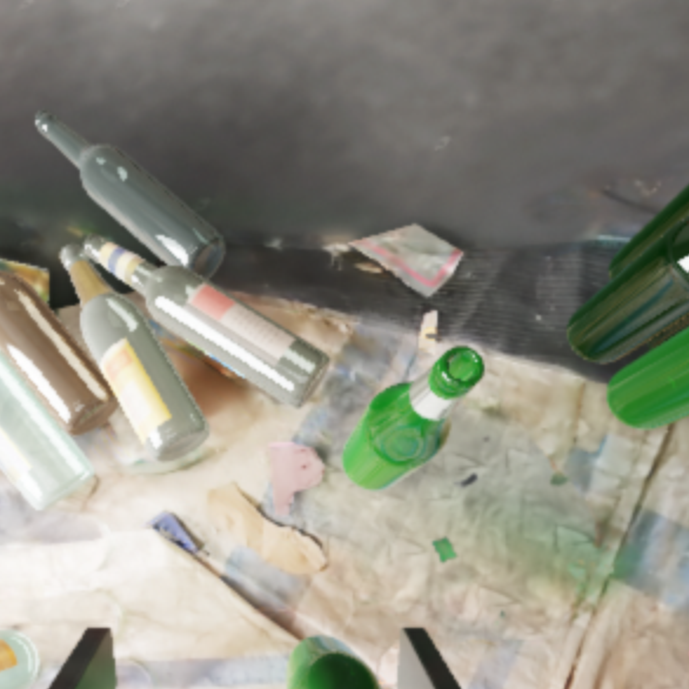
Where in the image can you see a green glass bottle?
(372,447)

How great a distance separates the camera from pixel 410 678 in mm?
114

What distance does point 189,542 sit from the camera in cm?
44.9

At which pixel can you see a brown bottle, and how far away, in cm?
(48, 368), 45.0 cm

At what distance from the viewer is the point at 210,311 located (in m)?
0.512

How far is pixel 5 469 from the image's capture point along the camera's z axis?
401 mm
